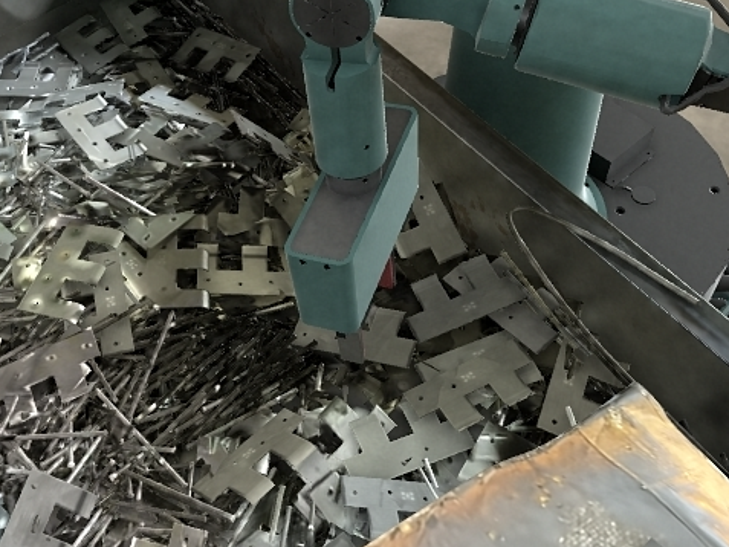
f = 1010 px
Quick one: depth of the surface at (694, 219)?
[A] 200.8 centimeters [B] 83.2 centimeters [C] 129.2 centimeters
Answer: C
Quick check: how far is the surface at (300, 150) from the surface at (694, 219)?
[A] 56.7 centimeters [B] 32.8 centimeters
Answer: A
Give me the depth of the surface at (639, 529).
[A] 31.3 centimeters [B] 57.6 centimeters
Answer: B
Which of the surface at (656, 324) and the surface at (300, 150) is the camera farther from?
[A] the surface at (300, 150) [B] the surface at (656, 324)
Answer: A
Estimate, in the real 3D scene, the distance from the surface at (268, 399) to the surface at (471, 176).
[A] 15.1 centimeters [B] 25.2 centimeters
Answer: B
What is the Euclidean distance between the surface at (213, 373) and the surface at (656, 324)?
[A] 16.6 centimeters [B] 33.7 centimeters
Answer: B
